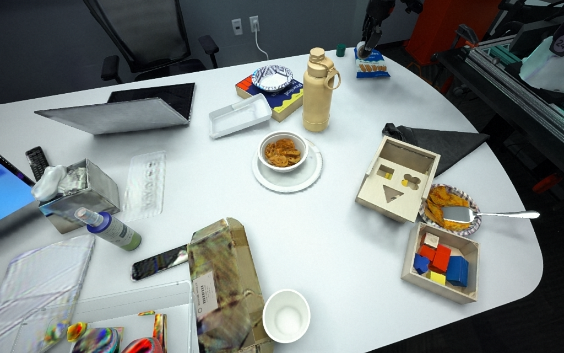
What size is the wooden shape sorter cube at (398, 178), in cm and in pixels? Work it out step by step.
True span ≈ 19.4 cm
Edges: (384, 215), (412, 145)
Span in pixels = √((412 − 384)² + (215 − 145)²) = 75 px
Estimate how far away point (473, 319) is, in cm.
114.3
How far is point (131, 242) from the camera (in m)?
0.629
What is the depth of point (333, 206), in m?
0.692
